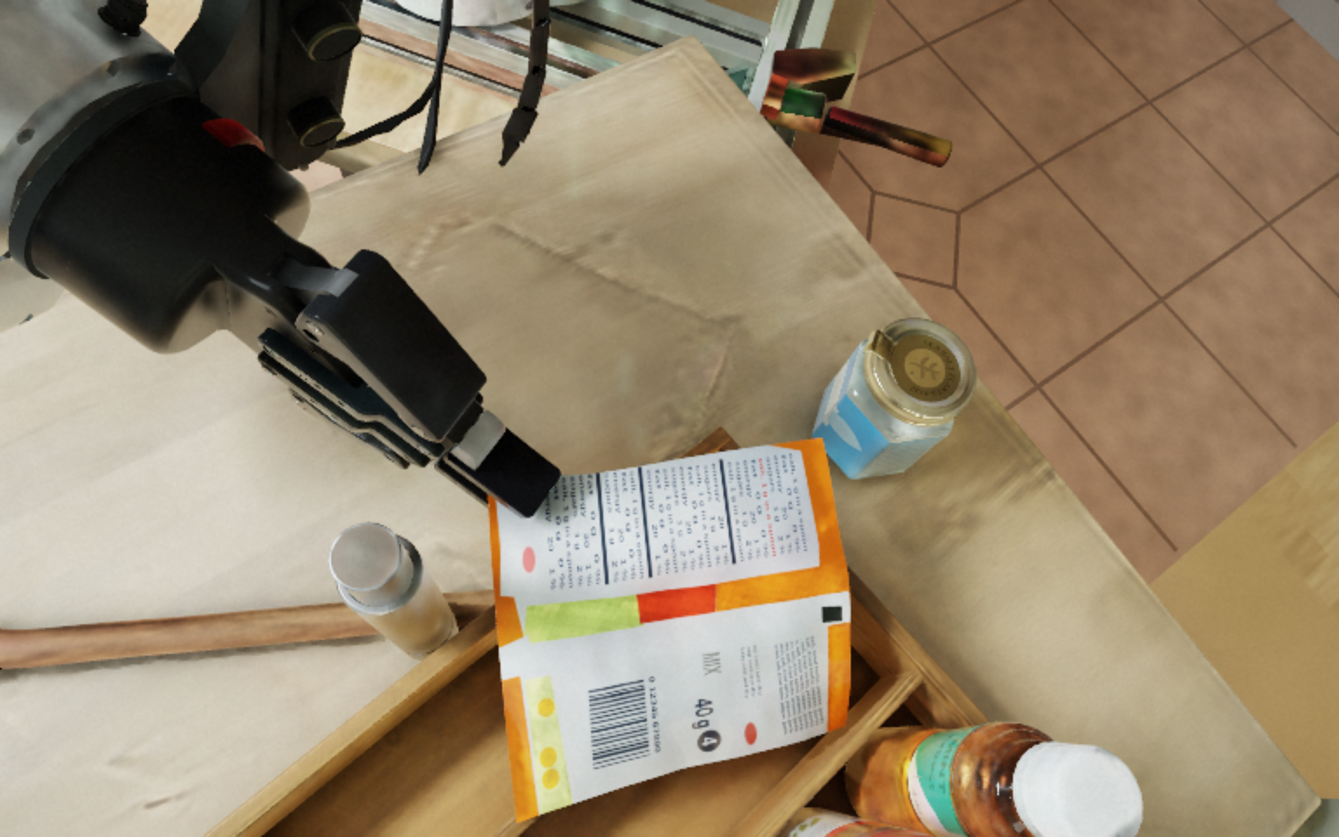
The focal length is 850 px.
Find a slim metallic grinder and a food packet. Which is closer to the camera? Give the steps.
Slim metallic grinder: at (398, 600), depth ~ 25.1 cm
Food packet: at (659, 633), depth ~ 31.1 cm
Compare the depths: 25.1 < 31.1
Answer: slim metallic grinder
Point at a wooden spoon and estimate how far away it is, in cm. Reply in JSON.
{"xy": [30, 647], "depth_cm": 33.8}
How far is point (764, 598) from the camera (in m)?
0.32
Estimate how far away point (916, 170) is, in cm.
171.2
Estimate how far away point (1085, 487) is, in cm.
150.0
